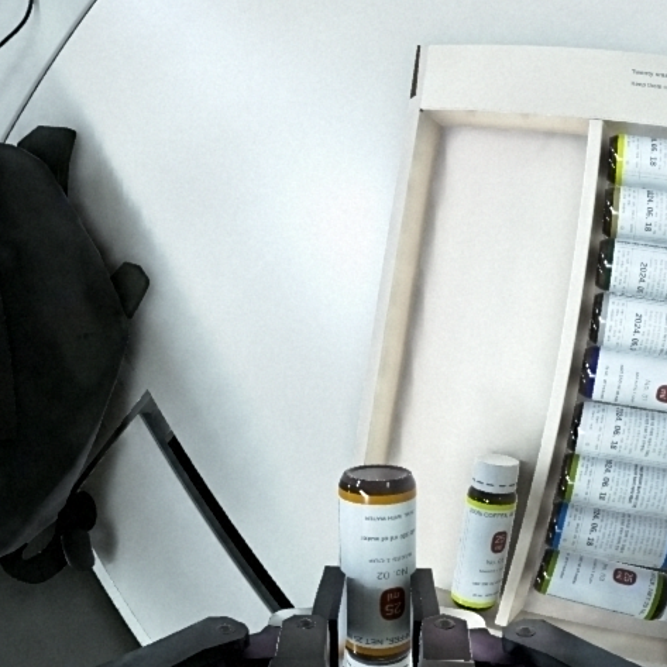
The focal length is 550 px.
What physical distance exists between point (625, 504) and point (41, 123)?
0.55 m

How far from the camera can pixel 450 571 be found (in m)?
0.27

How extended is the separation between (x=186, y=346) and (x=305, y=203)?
122 mm

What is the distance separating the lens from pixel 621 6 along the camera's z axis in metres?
0.22

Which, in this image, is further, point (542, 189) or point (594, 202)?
point (542, 189)

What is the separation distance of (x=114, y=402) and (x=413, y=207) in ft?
0.86

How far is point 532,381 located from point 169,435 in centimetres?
25.6

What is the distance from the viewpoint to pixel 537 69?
0.22 meters

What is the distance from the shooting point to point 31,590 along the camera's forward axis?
1.199 feet

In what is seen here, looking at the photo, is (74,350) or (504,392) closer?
(504,392)

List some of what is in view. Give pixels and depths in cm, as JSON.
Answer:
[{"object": "small white bottle", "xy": [380, 549], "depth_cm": 15.3}]

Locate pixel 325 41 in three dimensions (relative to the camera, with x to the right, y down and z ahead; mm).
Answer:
(-8, -178, 305)

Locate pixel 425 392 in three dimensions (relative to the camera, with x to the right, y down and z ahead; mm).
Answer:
(46, 30, 275)

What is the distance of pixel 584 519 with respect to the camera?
0.710ft

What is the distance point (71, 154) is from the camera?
0.42 metres

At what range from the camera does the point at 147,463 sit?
370 millimetres

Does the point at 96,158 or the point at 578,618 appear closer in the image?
the point at 578,618

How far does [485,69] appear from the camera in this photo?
0.761ft
